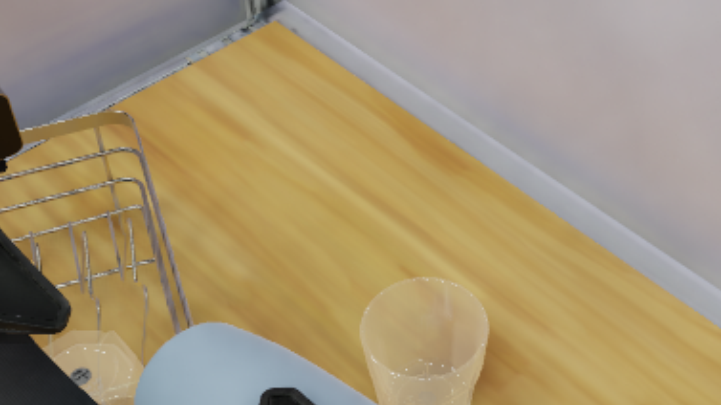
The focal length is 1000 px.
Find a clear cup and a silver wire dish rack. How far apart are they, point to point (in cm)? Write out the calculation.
Clear cup: at (433, 318), depth ≈ 70.0 cm
Silver wire dish rack: at (54, 127), depth ≈ 74.7 cm
Difference in the image plane ≈ 31.7 cm
Depth difference = 74.7 − 70.0 = 4.7 cm
Total distance = √(difference in the image plane² + depth difference²) = √(31.7² + 4.7²) = 32.0 cm
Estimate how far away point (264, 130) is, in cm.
91.1
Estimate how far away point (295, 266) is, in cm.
80.2
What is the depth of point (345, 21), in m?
1.006
